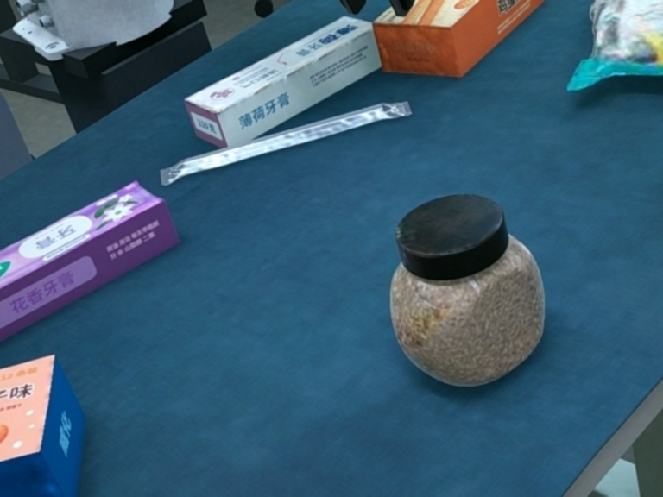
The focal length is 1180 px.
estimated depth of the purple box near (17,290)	0.895 m.
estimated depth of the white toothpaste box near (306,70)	1.094 m.
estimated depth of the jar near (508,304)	0.693 m.
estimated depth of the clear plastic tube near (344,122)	1.045 m.
